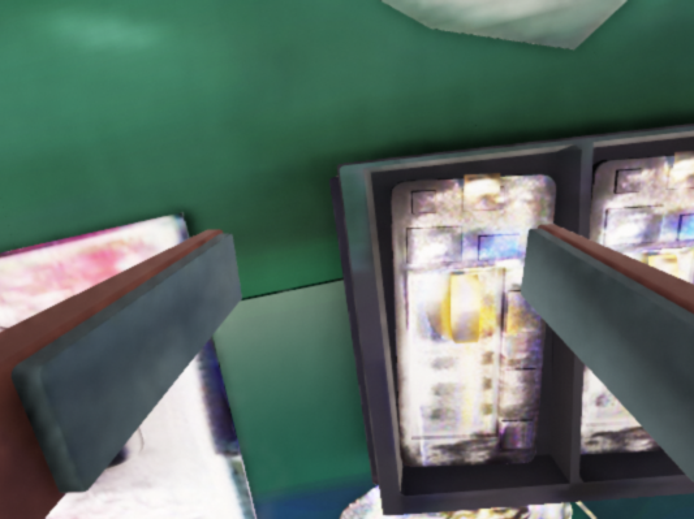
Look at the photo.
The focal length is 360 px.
how much sideways and how much vertical for the gripper to target the phone board at pixel column 494, row 338
(Unit: inches)
Move 2.4 inches right and 2.6 inches down.

How far left/right, up/down and in/out from the fingertips is pixel column 285, row 425? (Unit: inches)
2.4 inches left, 6.1 inches down and 3.4 inches forward from the fingertips.

Left/right offset of pixel column 206, row 514 with respect to the end effector? (Unit: inches)
Approximately 4.9 inches left.

Find the distance between the phone board at pixel column 494, row 338 and the camera. (Unit: inches)
Roughly 7.2 inches.

Pixel column 206, row 514 — how far ahead of the fingertips along the approach axis? (Unit: inches)
About 3.2 inches along the axis.

For pointing straight at pixel column 206, row 514, is the needed shift up or down in the camera frame?
Direction: down.

